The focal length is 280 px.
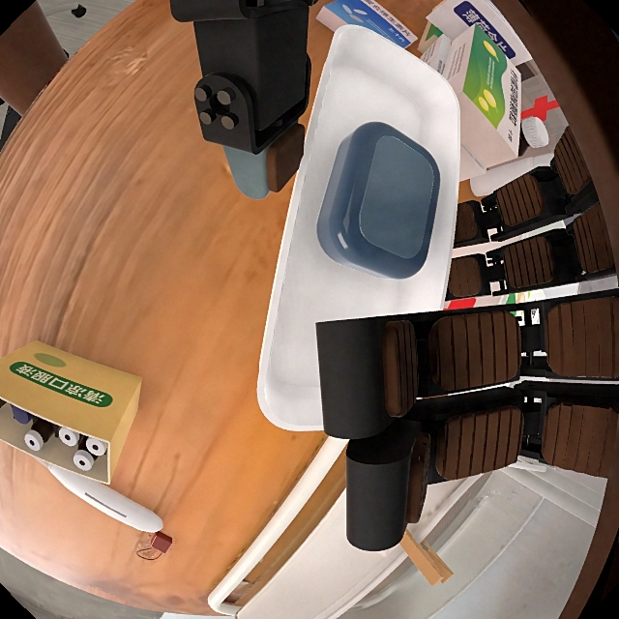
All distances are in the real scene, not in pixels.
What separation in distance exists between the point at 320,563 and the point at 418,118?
1.107 feet

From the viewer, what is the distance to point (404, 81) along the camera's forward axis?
0.116 meters

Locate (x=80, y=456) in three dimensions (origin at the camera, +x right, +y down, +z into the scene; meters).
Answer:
(-0.118, 0.076, 0.099)

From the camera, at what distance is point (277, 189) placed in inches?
3.25

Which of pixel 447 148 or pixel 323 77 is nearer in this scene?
pixel 323 77

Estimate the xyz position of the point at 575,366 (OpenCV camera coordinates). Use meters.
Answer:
(0.062, 0.013, 0.045)

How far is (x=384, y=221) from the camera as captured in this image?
9.9 cm

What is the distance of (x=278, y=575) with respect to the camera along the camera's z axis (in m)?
0.200

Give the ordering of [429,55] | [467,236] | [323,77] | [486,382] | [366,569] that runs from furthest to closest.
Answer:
[429,55], [366,569], [467,236], [323,77], [486,382]

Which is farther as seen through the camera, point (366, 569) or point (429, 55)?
point (429, 55)

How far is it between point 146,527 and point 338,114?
349mm

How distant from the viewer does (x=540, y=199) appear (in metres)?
0.077

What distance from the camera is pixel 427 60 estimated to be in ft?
0.659

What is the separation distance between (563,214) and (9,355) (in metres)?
0.306

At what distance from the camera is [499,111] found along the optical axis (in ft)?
0.523

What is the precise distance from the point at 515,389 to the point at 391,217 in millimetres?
74

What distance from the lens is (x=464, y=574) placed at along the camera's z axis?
0.832ft

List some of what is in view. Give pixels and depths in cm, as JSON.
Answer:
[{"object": "wooden clothespin", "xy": [442, 571], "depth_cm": 10.5}, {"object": "small dark blue case", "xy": [377, 214], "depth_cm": 9.8}]
